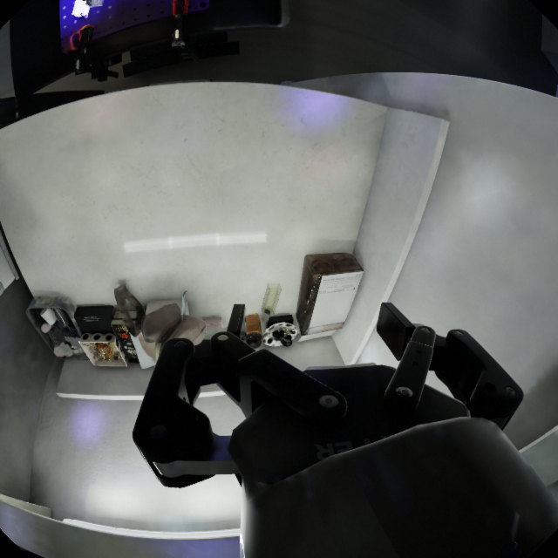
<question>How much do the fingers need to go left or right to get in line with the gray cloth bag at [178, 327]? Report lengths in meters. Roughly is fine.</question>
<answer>0.21 m to the left to line up with the gray cloth bag at [178, 327].</answer>
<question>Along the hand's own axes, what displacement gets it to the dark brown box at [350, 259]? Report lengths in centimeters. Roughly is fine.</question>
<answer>The hand-frame displacement from the fingertips to the dark brown box at [350, 259] is 16 cm to the right, 7 cm down and 40 cm forward.</answer>
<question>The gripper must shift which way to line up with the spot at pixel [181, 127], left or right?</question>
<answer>The spot at pixel [181, 127]? left.</answer>
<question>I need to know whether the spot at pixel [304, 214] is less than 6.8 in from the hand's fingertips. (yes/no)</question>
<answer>No</answer>
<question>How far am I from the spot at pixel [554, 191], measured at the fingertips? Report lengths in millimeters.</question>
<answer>The spot at pixel [554, 191] is 306 mm away.</answer>
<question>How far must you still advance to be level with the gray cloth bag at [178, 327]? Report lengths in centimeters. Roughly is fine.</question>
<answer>Approx. 27 cm.</answer>
